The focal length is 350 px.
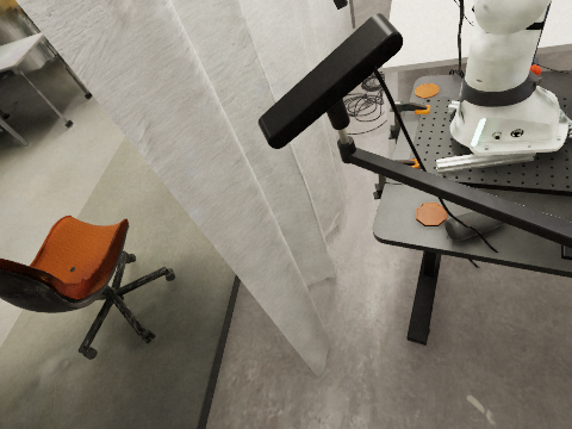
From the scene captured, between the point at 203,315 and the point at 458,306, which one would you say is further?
the point at 203,315

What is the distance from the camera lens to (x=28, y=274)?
4.049ft

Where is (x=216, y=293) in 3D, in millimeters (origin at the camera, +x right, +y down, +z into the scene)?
(-380, 427, 1843)

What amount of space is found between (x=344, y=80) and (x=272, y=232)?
48.7cm

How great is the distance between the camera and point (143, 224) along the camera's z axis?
2.316 meters

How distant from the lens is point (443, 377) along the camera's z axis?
1368 millimetres

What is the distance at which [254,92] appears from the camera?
87.0 cm

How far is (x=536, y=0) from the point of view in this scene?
0.525 m

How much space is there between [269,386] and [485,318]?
93.2 cm

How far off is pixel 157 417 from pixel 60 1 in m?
1.685

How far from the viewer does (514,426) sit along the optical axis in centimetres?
123.6

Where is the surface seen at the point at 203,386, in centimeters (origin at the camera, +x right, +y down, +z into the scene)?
(-38.4, 79.2, 156.8)

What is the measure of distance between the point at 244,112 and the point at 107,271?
1.101 meters

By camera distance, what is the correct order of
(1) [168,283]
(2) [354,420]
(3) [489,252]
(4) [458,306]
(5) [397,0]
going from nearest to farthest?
(3) [489,252] → (2) [354,420] → (4) [458,306] → (5) [397,0] → (1) [168,283]

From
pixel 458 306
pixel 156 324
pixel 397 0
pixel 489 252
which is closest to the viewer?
pixel 489 252

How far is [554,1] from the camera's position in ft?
4.425

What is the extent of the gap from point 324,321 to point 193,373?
0.670m

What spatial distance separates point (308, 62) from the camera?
1.222m

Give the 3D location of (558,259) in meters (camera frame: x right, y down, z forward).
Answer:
(0.515, 0.085, 0.697)

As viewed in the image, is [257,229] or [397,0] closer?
[257,229]

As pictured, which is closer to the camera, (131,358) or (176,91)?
(176,91)

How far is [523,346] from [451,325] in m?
0.243

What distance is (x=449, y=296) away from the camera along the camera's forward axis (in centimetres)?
154.1
